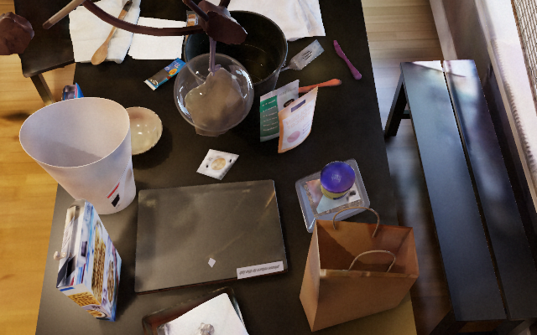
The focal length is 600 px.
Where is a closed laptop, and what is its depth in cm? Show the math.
Position in the image: (228, 244)
Edge pixels: (136, 243), (280, 221)
Size in the image = √((280 - 136)² + (243 - 221)²) = 146 px
Physical size ≈ 38.8 cm
Depth = focal length × physical size / size in the image = 600 × 38.8 / 146 = 159.5 cm
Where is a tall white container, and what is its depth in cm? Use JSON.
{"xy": [86, 162], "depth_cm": 166.6}
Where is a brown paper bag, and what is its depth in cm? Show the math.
Position in the image: (341, 261)
Edge pixels: (303, 277), (415, 244)
Size in the image = √((415 - 303)² + (277 - 244)²) = 117 px
Physical size ≈ 28.5 cm
Depth = focal length × physical size / size in the image = 600 × 28.5 / 117 = 146.2 cm
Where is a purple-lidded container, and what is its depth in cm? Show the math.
Position in the image: (341, 181)
Edge pixels: (319, 177), (354, 177)
Size in the image = 354 - 319 = 35 px
Physical size ≈ 9.2 cm
Depth = focal length × physical size / size in the image = 600 × 9.2 / 35 = 157.7 cm
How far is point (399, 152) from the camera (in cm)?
264.5
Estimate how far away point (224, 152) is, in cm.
175.2
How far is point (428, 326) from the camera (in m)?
2.26
